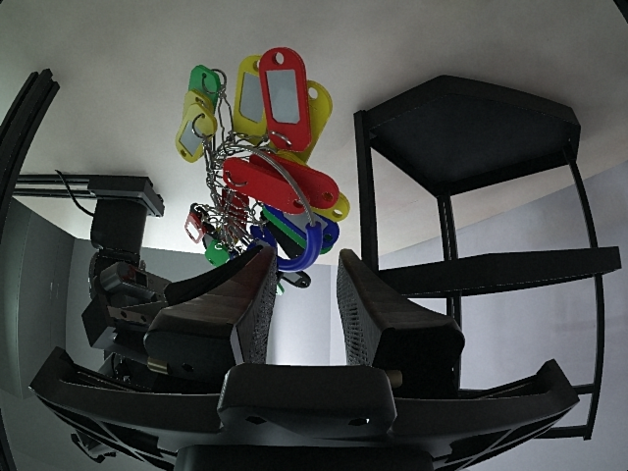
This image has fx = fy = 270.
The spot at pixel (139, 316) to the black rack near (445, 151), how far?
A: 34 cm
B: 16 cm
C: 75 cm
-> A: 34 cm
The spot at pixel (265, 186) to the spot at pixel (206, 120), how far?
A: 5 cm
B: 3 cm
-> A: 5 cm
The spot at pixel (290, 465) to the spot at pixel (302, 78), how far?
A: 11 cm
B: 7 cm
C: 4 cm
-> A: 11 cm
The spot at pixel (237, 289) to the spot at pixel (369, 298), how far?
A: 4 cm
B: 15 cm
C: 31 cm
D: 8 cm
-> A: 4 cm
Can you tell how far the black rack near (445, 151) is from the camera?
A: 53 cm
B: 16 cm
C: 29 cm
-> C: 29 cm
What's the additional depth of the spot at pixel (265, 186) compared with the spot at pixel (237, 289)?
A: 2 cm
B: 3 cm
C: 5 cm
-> C: 5 cm
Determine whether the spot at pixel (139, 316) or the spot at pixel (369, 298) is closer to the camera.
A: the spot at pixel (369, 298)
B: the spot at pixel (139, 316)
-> A: the spot at pixel (369, 298)
